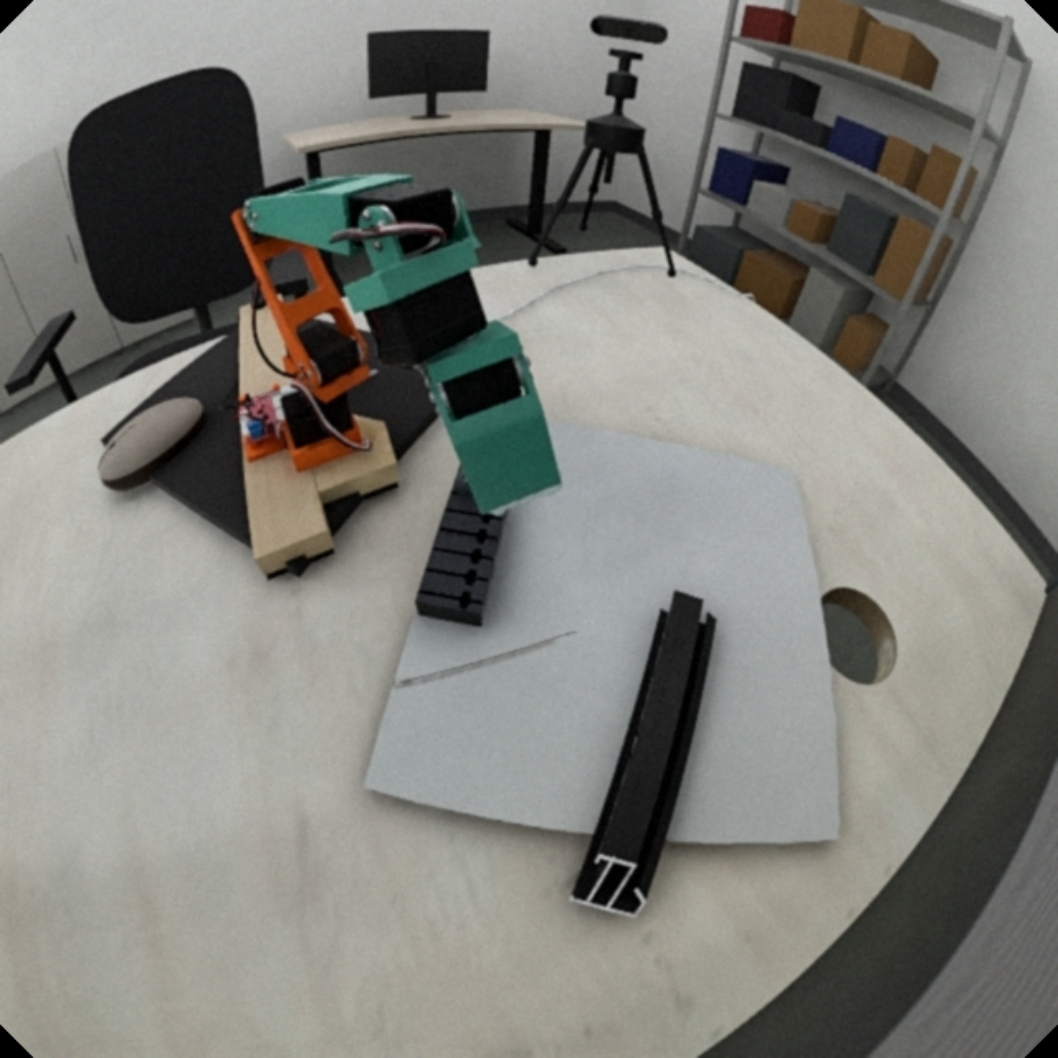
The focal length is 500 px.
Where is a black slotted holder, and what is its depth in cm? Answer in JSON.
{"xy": [450, 561], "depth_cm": 28.4}
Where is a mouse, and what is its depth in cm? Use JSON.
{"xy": [152, 432], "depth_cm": 32.6}
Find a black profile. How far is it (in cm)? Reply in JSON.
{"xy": [625, 829], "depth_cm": 19.3}
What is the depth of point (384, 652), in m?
0.28
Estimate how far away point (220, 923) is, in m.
0.17
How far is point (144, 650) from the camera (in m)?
0.26
